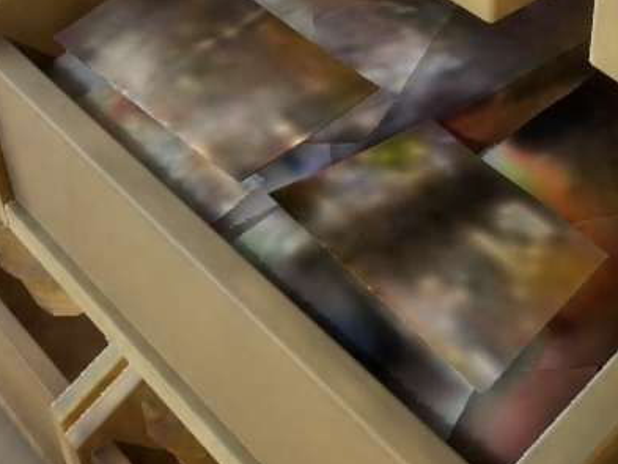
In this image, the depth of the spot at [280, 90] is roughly 236 mm.
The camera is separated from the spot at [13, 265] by 375 mm.
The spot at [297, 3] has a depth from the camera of 263 mm.
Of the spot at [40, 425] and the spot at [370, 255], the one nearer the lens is the spot at [370, 255].
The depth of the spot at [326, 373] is 189 mm.
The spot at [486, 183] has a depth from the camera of 213 mm.
